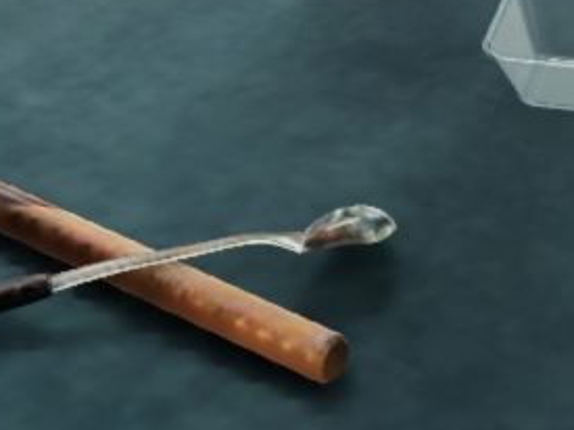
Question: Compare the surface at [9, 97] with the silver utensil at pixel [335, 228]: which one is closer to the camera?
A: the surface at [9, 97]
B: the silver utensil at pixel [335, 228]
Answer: B

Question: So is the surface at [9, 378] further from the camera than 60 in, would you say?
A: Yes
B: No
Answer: B

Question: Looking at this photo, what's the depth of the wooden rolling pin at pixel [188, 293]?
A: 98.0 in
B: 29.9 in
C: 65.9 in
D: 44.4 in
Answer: B

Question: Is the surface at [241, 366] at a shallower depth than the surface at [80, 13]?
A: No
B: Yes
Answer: B

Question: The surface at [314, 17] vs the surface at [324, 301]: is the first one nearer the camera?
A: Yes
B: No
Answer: B

